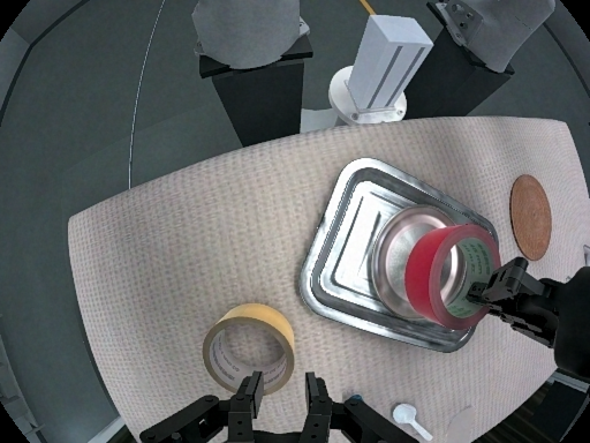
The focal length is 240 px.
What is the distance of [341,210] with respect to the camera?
26.2 cm

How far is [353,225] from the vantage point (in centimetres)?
26.8

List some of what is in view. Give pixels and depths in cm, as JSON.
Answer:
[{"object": "brown round woven coaster", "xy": [529, 234], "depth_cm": 26.5}, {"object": "yellow tape", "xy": [216, 346], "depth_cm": 22.0}, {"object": "white plastic spoon", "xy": [405, 410], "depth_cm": 23.9}, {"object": "red tape", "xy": [422, 257], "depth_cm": 19.5}]

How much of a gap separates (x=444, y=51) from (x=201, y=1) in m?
0.514

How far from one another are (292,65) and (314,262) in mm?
281

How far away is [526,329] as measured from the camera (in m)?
0.118

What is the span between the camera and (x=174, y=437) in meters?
0.069

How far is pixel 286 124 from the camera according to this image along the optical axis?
48.0cm

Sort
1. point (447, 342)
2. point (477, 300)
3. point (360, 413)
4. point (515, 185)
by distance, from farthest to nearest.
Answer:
point (515, 185) > point (447, 342) > point (477, 300) > point (360, 413)

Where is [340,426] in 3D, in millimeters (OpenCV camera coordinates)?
(27, 122, 104)

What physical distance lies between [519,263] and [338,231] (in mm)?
190

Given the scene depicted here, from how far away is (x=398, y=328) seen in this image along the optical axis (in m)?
0.241

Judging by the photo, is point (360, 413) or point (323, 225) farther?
point (323, 225)

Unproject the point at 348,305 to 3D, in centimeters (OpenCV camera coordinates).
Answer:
(6.1, 9.5, 25.4)

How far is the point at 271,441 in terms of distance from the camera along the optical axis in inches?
3.11

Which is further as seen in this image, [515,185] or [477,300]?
[515,185]

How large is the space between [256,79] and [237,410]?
0.390 m

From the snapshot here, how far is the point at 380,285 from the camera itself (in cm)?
25.5
